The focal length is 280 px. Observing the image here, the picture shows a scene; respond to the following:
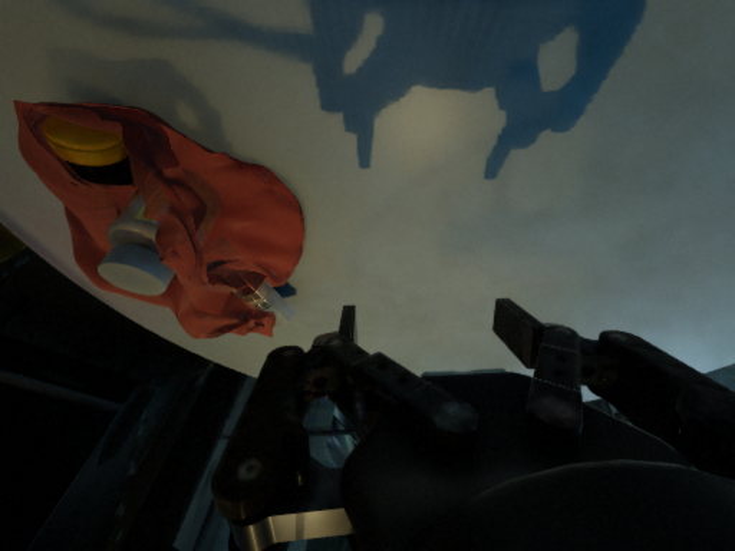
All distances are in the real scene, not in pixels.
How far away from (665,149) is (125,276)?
36.4 cm

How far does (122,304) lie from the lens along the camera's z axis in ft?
1.457

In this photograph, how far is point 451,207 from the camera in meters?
0.230

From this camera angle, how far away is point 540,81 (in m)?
0.159

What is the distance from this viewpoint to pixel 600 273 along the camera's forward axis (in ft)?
0.865

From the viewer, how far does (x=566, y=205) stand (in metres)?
0.216

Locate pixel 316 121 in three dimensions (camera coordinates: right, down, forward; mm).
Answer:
(-35, -107, 192)

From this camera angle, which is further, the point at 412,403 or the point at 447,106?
the point at 447,106

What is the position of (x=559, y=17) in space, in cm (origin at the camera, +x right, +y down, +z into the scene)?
(9.6, -12.9, 13.9)

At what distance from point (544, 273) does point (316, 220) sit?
228mm

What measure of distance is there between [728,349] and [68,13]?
67.0 cm

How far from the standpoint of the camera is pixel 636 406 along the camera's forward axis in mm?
99

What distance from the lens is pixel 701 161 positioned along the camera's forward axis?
0.180 m

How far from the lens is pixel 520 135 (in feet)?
0.599

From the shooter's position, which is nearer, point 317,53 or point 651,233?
point 317,53

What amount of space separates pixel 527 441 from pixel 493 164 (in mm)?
184

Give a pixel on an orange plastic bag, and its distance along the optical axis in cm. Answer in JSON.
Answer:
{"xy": [236, 230], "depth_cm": 22.6}

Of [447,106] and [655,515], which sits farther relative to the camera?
[447,106]
